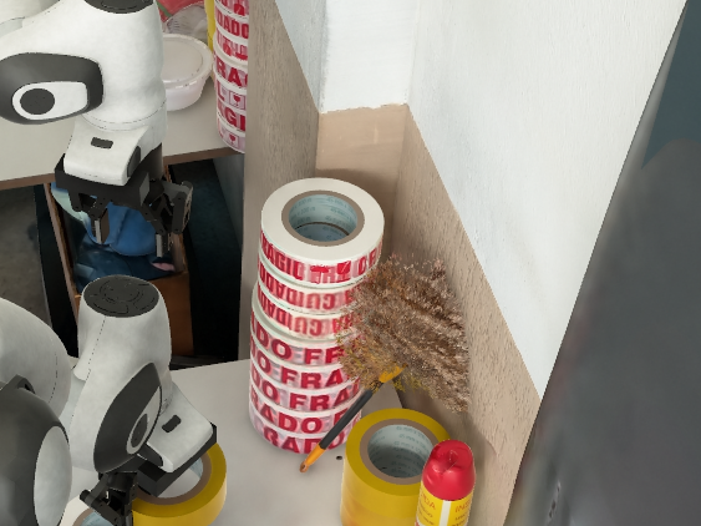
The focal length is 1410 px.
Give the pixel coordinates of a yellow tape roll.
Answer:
(370,484)

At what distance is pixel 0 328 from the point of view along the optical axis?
96.2cm

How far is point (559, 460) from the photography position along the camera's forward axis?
3.178 ft

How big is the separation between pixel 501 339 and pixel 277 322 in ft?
1.020

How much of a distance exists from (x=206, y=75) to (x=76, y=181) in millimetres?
801

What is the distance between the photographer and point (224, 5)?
1.986 meters

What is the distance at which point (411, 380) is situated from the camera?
165.6 centimetres

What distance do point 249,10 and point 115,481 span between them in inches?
30.03

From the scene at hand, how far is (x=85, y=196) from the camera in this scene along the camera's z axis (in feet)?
5.059

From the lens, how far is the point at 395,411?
1684 mm

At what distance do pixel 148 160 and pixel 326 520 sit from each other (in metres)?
0.531

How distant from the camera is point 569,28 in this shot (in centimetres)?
116.5

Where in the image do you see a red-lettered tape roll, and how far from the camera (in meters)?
[299,379], 1.685 meters

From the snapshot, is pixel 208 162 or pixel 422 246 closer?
pixel 422 246

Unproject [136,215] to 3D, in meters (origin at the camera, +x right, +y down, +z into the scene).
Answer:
(-0.373, -0.083, 2.452)

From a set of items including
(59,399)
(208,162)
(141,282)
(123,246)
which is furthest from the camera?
(208,162)

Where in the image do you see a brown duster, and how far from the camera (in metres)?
(410,327), 1.533 metres

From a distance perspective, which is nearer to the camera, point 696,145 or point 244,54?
point 696,145

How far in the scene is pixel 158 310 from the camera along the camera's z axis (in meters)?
1.304

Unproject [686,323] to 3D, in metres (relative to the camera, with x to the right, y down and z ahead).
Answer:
(0.186, 0.033, 0.778)
